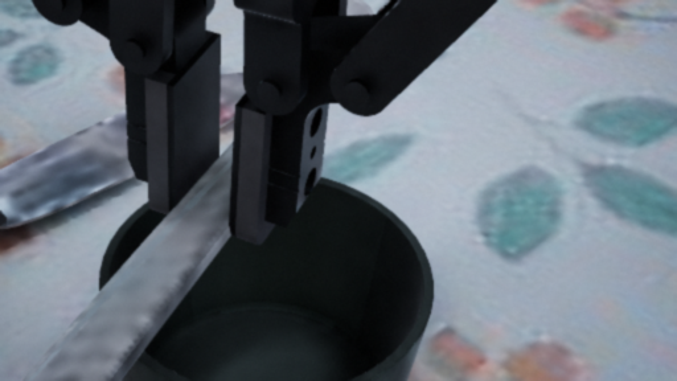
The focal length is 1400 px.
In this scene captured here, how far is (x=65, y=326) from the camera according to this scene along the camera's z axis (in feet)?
1.245

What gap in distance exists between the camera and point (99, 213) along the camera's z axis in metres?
0.415

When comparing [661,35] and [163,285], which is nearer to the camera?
[163,285]

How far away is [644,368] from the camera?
15.02 inches

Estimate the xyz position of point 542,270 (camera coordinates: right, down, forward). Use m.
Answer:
(0.059, 0.023, 0.408)

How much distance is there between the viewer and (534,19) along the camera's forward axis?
0.510 m

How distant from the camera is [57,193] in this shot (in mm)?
412

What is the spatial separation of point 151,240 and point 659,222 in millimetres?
191

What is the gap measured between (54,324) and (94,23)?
0.388 feet

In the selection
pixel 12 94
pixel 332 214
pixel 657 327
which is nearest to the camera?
pixel 332 214

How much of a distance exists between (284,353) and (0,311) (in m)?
0.080

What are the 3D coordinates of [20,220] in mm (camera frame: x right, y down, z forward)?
(-91, 9, 403)

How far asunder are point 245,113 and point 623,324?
15.8cm

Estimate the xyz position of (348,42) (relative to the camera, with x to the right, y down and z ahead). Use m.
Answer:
(0.002, -0.028, 0.270)

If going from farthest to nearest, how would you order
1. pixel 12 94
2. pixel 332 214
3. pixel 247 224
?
pixel 12 94
pixel 332 214
pixel 247 224

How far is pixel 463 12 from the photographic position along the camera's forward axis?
0.811ft

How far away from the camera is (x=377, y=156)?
44.4 centimetres

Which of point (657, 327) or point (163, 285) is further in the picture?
point (657, 327)

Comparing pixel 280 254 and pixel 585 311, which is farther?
pixel 585 311

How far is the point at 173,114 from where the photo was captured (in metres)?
0.289

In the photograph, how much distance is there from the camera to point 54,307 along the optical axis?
1.261 ft

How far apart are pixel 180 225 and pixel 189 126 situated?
2.1 cm

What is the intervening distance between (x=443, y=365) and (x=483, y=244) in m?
0.051
